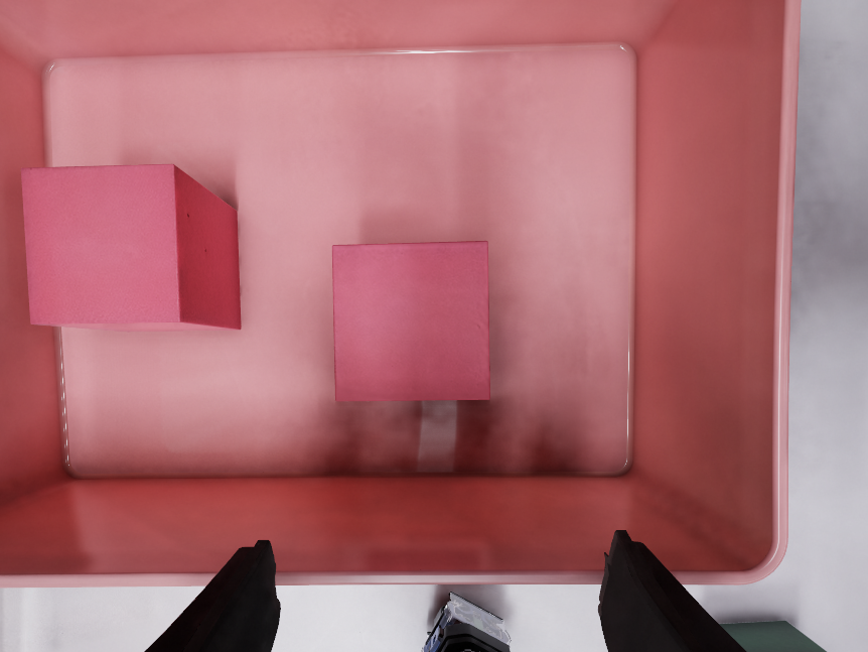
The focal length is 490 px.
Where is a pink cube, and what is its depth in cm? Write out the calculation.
Pixel: (103, 260)
Edge pixels: (129, 165), (133, 331)
Apparent size = √((133 − 129)² + (331 − 165)²) = 166 px
True size ≈ 6.5 cm
Depth = focal length × true size ÷ apparent size = 490 × 6.5 ÷ 166 = 19.2 cm
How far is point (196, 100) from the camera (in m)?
0.243
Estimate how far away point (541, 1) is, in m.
0.209
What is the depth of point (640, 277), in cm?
23.3
